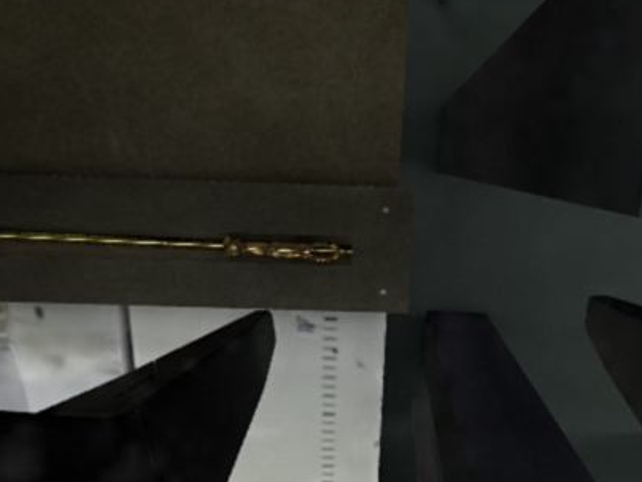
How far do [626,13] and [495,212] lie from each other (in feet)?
2.35

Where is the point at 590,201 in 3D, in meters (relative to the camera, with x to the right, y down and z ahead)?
(0.147, -0.022, 0.195)

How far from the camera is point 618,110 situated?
6.84 inches

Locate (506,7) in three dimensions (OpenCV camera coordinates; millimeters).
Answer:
(377, -467, 768)

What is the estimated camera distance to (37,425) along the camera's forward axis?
51 millimetres

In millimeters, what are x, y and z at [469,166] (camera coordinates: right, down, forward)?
(204, -100, 515)

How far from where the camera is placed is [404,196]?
163 mm

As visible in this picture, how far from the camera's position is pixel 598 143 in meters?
0.19

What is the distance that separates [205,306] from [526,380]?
0.60 m

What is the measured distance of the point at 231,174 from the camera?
176 millimetres

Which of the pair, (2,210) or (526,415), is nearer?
(2,210)

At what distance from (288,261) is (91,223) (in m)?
0.08

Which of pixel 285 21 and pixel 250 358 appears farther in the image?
pixel 285 21

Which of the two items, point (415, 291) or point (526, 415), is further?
point (415, 291)

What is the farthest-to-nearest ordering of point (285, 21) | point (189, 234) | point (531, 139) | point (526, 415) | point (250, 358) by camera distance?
point (526, 415)
point (531, 139)
point (189, 234)
point (285, 21)
point (250, 358)

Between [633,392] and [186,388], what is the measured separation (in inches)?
3.70

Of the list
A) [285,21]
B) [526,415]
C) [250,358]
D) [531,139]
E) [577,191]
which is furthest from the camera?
[526,415]

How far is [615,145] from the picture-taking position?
0.17 metres

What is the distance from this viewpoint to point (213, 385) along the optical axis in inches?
3.28

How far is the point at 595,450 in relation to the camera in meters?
0.90

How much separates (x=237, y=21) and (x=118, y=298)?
4.96 inches

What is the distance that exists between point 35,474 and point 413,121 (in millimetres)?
875

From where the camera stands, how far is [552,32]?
262mm
